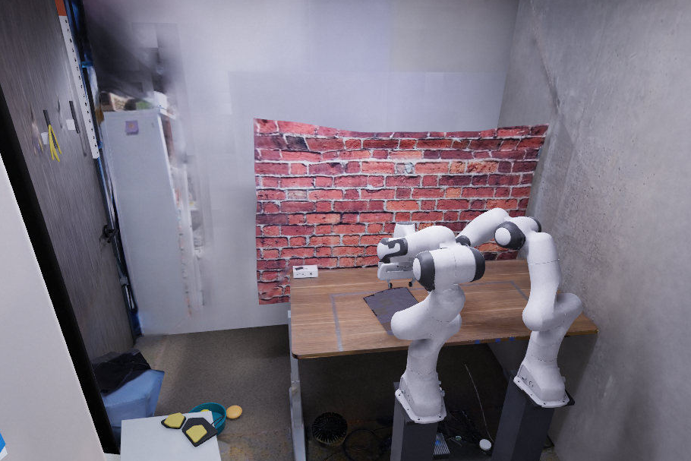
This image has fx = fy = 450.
Width-wise, the black round ribbed disc comes in at 0.7 ft.
